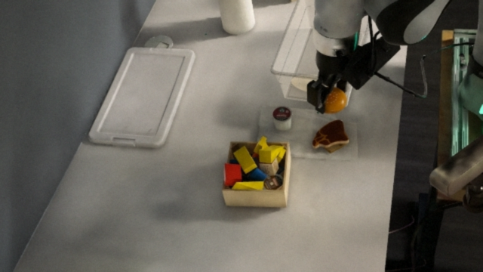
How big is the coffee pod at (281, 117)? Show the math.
True size ≈ 6.0 cm
Opposite edges: (281, 105), (281, 131)
Size in the image = 131 − 105 = 26 px
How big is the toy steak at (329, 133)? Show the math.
True size ≈ 7.2 cm
Opposite edges: (314, 137), (344, 130)
Size in the image = √((344 − 314)² + (137 − 130)²) = 31 px
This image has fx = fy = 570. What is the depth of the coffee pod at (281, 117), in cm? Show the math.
Depth = focal length × true size / size in the image = 570 × 6.0 / 26 = 131.5 cm
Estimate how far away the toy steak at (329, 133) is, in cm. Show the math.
Depth = focal length × true size / size in the image = 570 × 7.2 / 31 = 132.4 cm
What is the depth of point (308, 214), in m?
1.20
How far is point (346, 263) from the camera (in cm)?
111.4
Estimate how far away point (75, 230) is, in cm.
124.8
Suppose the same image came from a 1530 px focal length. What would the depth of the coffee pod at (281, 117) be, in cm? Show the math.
Depth = focal length × true size / size in the image = 1530 × 6.0 / 26 = 353.1 cm
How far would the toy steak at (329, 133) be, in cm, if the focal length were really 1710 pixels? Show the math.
Depth = focal length × true size / size in the image = 1710 × 7.2 / 31 = 397.2 cm
